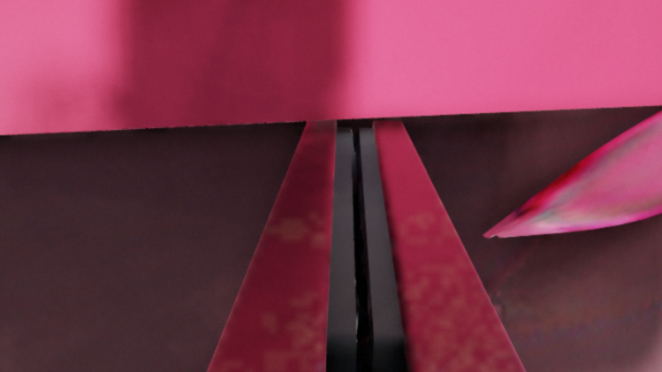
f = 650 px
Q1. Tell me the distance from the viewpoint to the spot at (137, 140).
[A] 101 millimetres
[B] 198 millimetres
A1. [A]

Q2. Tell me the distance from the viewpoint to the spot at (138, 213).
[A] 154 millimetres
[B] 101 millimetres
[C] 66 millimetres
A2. [B]

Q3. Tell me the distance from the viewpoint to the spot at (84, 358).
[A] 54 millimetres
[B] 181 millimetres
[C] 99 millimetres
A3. [C]

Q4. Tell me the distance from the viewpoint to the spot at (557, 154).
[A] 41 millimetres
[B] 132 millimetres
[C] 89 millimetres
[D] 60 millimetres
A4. [B]

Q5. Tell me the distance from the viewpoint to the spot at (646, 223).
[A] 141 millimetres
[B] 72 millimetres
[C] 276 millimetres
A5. [A]

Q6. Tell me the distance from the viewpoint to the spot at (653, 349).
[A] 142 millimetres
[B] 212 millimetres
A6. [A]

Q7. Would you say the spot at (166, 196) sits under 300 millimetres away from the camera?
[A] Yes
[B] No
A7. [A]

